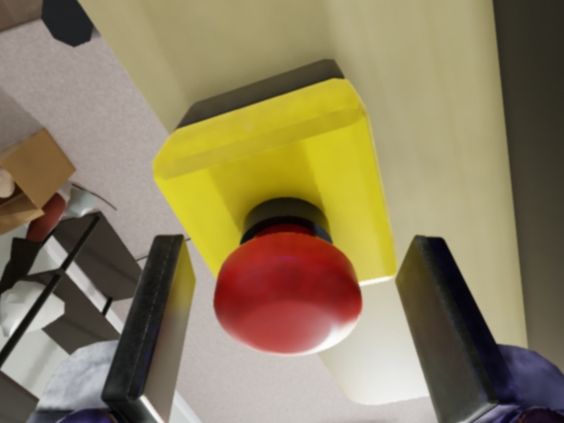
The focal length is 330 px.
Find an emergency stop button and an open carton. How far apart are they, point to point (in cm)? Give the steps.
Emergency stop button: at (252, 197), depth ≈ 10.1 cm
Open carton: at (16, 180), depth ≈ 114.3 cm
Difference in the image plane ≈ 88.3 cm
Depth difference = 114.3 - 10.1 = 104.2 cm
Total distance = √(difference in the image plane² + depth difference²) = √(88.3² + 104.2²) = 136.6 cm
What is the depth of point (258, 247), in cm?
7.8
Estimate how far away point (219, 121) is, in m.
0.11
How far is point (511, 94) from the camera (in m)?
0.13
